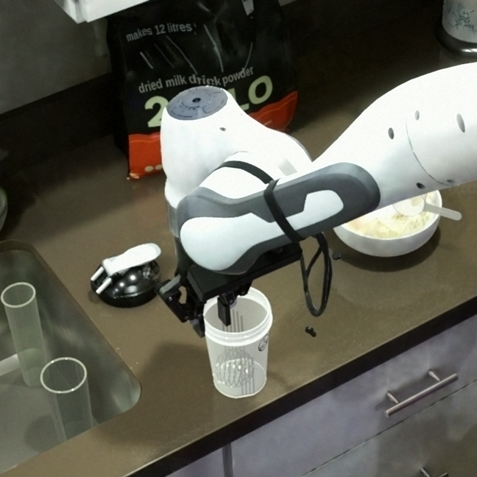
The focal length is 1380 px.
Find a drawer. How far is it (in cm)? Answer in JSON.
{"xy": [475, 447], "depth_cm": 223.0}
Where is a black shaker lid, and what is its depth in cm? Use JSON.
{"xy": [133, 275], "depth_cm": 193.5}
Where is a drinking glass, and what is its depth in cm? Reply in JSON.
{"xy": [69, 424], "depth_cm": 201.1}
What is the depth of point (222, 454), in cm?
187.4
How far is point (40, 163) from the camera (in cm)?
217.8
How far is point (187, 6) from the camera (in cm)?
200.2
